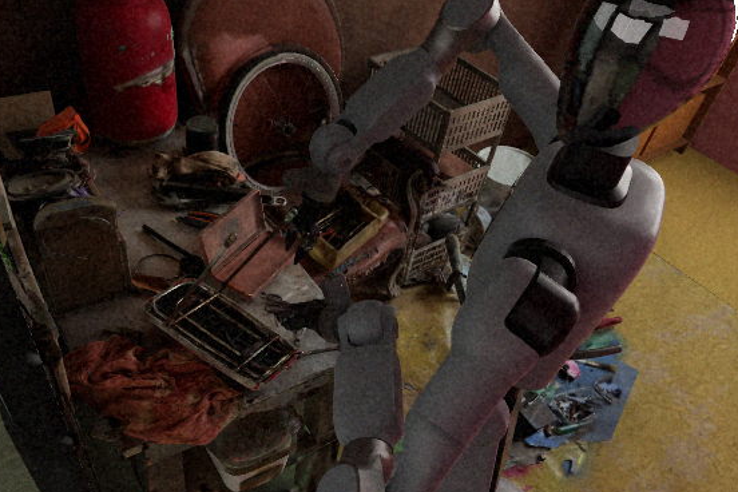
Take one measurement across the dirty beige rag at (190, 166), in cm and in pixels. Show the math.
Actual size ≈ 24.3 cm
Opposite edges: (152, 163), (239, 170)
Size in pixels = √((239 − 152)² + (170 − 163)²) = 87 px
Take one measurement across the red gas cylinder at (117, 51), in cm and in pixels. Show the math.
Actual size ≈ 25.4 cm
Opposite edges: (81, 57), (173, 42)
Size in pixels = √((173 − 81)² + (57 − 42)²) = 93 px
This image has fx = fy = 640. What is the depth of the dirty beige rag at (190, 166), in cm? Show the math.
Depth = focal length × actual size ÷ size in pixels = 640 × 24.3 ÷ 87 = 178.8 cm
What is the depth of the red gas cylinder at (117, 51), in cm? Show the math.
Depth = focal length × actual size ÷ size in pixels = 640 × 25.4 ÷ 93 = 174.8 cm
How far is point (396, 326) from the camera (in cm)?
105.7
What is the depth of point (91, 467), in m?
1.211
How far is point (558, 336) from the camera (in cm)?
78.2
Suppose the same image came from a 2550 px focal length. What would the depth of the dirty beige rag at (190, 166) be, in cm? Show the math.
Depth = focal length × actual size ÷ size in pixels = 2550 × 24.3 ÷ 87 = 712.2 cm
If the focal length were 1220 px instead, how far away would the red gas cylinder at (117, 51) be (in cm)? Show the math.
Depth = focal length × actual size ÷ size in pixels = 1220 × 25.4 ÷ 93 = 333.2 cm
